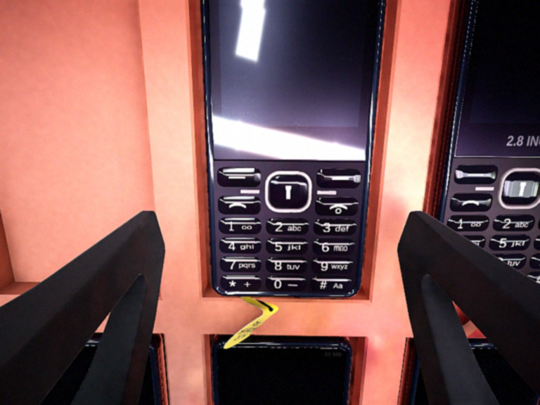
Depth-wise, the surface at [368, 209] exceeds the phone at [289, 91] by two centimetres.
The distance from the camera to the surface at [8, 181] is thirteen centimetres.
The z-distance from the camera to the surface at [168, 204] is twelve centimetres.
